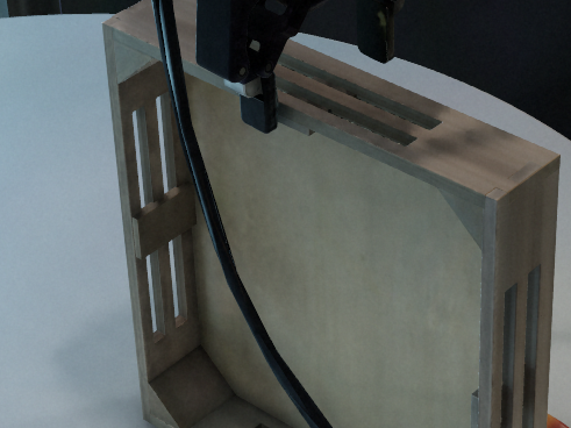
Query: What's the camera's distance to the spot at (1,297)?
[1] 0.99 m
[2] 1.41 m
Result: 2
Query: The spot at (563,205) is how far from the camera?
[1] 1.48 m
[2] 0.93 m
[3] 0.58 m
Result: 1
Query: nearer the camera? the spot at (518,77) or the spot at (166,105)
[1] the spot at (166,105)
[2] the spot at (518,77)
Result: 1
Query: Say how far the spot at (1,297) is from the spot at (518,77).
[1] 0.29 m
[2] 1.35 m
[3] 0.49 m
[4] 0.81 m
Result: 2
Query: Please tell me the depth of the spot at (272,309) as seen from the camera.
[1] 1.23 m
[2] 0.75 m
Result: 1
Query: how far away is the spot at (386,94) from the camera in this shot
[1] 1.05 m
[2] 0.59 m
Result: 1
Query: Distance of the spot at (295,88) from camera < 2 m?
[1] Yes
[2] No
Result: 1
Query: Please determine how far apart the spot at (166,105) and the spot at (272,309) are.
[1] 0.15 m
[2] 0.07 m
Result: 1
